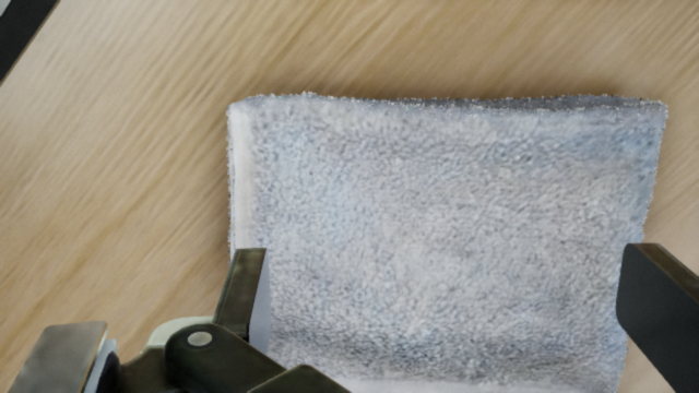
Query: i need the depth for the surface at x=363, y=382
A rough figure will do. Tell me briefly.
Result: Close to 11in.
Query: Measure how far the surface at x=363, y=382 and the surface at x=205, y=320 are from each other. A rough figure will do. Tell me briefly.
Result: About 7in, straight-line.
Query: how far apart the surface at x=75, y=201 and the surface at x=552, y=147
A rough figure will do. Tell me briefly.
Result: 8in or so.
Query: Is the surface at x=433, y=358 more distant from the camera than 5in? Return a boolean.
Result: true
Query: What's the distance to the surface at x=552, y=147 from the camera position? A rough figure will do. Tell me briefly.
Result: Around 10in.
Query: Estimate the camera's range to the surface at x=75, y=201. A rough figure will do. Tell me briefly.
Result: Somewhere near 11in.
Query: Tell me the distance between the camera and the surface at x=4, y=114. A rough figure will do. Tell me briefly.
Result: Roughly 10in from the viewpoint.
